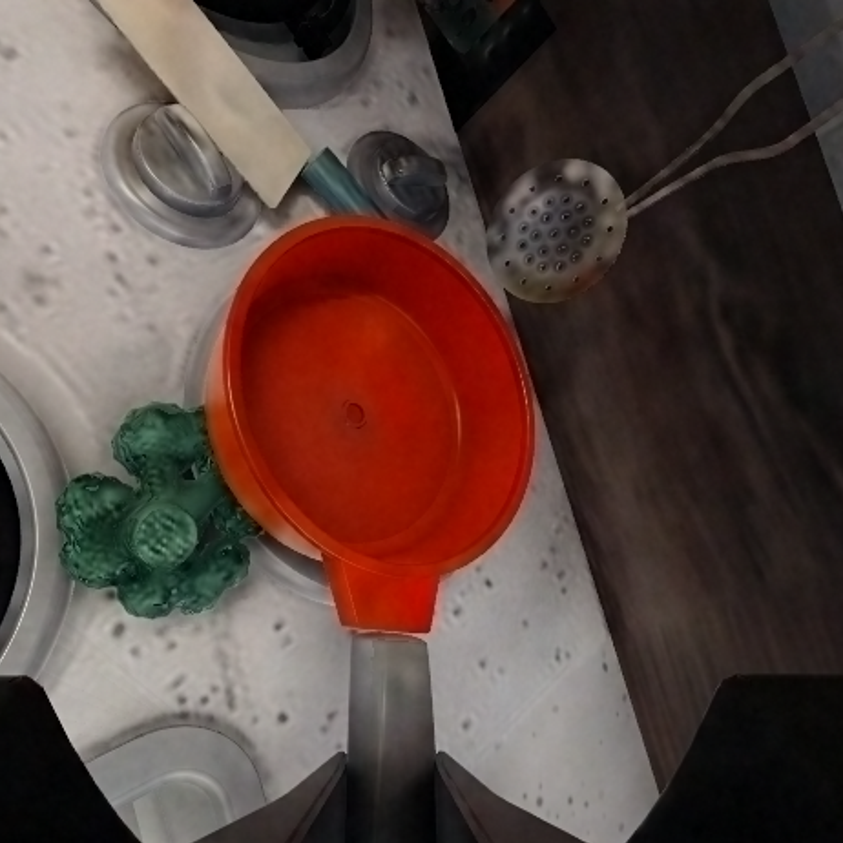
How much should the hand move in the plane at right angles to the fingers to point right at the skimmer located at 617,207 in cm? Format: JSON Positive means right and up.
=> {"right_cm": 7.0, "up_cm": 10.7}
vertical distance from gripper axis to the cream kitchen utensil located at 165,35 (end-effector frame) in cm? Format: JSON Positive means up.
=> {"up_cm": 16.0}
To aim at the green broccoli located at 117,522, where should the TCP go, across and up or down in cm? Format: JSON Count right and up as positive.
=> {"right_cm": -6.7, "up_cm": 3.6}
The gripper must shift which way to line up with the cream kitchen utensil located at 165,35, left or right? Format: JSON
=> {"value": "left"}
